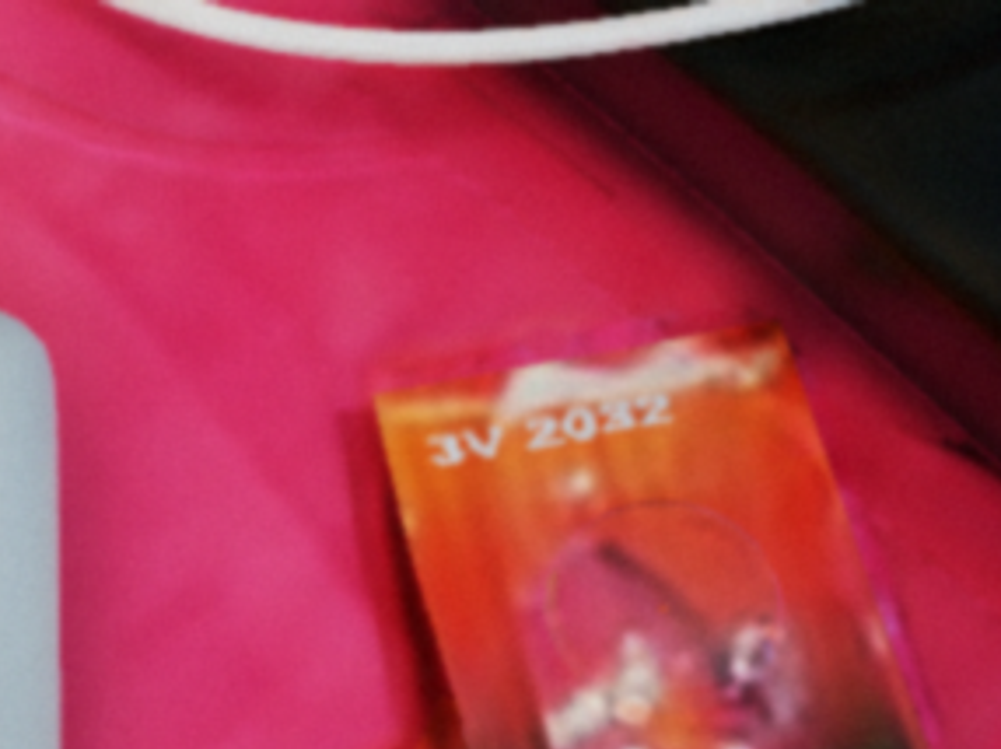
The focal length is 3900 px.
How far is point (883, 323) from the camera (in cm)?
39.9
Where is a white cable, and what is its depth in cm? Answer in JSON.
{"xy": [435, 50], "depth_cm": 39.8}
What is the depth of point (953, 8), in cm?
39.9
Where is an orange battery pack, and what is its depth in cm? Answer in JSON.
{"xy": [645, 624], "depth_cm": 38.4}
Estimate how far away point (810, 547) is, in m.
0.392
